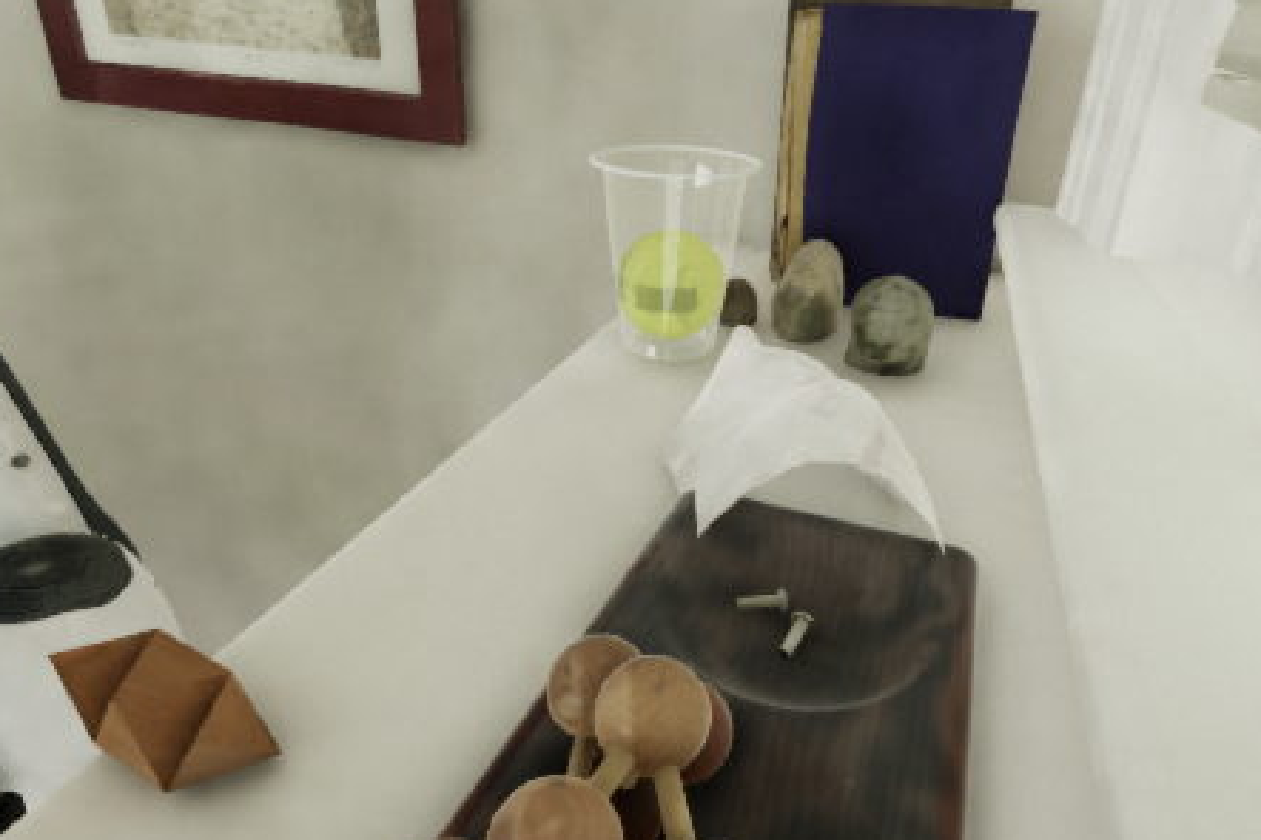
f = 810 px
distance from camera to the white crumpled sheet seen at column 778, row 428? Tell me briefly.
Approximately 29.2 centimeters.
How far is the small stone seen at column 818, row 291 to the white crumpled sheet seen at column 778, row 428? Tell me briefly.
22.4 centimeters or so.
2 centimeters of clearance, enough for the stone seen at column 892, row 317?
no
